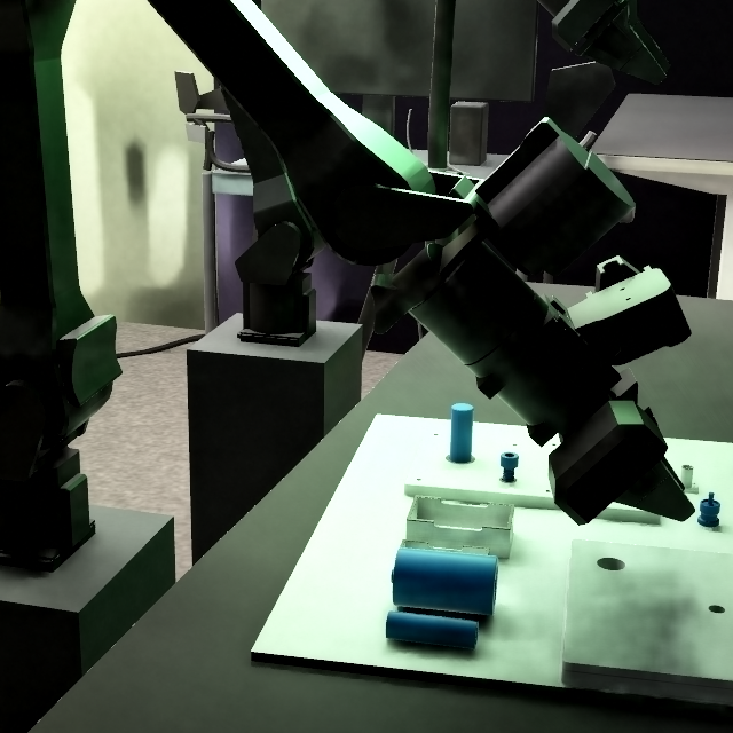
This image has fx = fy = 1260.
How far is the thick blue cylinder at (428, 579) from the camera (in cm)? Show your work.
Physical size ~ 6.0 cm
Opposite edges: (390, 576), (497, 586)
Size in the image = sqrt((497 - 390)**2 + (586 - 576)**2) = 107 px
Distance from the camera = focal length * physical size / size in the image = 1260 * 6.0 / 107 = 70.7 cm
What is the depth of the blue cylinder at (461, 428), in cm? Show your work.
Physical size ~ 4.3 cm
Opposite edges: (460, 462), (462, 403)
Size in the image = sqrt((462 - 460)**2 + (462 - 403)**2) = 59 px
Distance from the camera = focal length * physical size / size in the image = 1260 * 4.3 / 59 = 91.8 cm
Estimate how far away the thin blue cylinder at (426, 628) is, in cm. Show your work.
Physical size ~ 5.0 cm
Opposite edges: (386, 624), (477, 635)
Size in the image = sqrt((477 - 386)**2 + (635 - 624)**2) = 92 px
Distance from the camera = focal length * physical size / size in the image = 1260 * 5.0 / 92 = 68.5 cm
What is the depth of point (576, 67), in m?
2.350
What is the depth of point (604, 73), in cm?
234.1
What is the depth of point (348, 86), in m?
2.398
